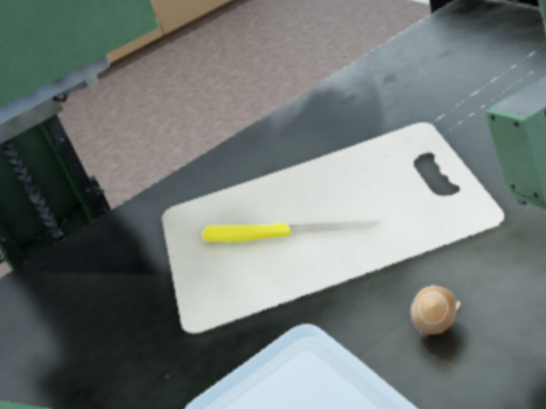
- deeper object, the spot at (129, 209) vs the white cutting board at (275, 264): The spot at (129, 209)
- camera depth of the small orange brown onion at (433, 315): 61.2 cm
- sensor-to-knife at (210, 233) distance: 80.8 cm
